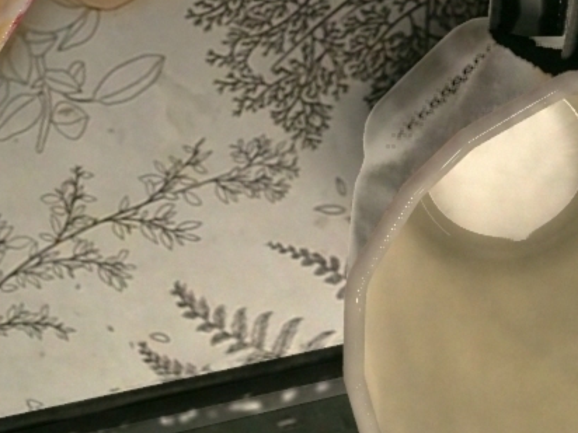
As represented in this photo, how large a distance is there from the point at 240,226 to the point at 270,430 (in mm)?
62

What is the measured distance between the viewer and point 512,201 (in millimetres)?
249

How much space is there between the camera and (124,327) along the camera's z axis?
0.273m

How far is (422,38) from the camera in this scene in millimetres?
243

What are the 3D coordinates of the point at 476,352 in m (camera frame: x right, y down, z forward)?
(0.041, 0.029, 0.212)

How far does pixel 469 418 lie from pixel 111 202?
116 millimetres

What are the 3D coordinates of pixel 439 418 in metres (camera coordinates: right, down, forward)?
(0.028, 0.038, 0.185)

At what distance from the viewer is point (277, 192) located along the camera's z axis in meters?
0.258

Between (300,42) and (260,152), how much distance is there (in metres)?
0.030

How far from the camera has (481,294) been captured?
237 millimetres

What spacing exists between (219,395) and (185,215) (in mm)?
57

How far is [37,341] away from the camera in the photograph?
0.276m

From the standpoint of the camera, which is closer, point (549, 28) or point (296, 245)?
point (549, 28)

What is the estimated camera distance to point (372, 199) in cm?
16.1

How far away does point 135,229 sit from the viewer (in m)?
0.263

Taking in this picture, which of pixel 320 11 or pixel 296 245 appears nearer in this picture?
pixel 320 11

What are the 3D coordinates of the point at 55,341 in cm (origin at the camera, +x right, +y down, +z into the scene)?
(-6.5, 3.5, 27.5)

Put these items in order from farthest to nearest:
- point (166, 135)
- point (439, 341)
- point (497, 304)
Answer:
point (166, 135) → point (497, 304) → point (439, 341)

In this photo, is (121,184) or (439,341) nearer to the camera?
(439,341)

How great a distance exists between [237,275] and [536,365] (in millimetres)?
89

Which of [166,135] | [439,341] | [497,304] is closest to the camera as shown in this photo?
[439,341]

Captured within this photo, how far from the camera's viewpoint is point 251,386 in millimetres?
284

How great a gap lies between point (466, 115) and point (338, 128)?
0.108 metres
